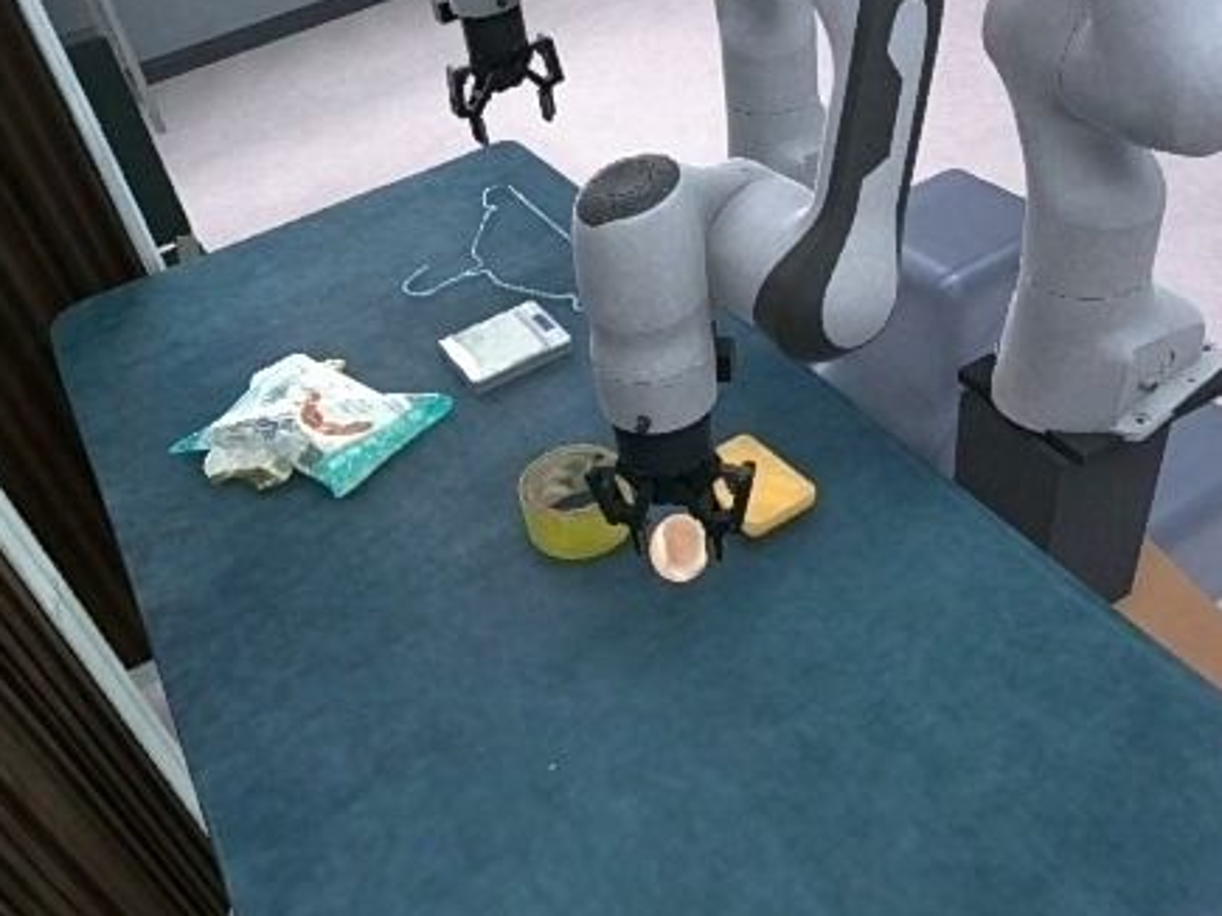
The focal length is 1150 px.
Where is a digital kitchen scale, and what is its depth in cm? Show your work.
Location: (507, 344)
Opposite edges: (455, 370), (555, 323)
Apparent span = sqrt((555 - 455)**2 + (370 - 323)**2) = 110 px
Real span ~ 12.9 cm
Distance = focal length * real span / apparent span = 1150 * 12.9 / 110 = 134.9 cm
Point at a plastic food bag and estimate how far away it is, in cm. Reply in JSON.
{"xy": [271, 467], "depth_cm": 120.9}
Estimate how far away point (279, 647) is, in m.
1.037
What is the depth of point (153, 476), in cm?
125.0
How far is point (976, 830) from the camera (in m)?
0.810
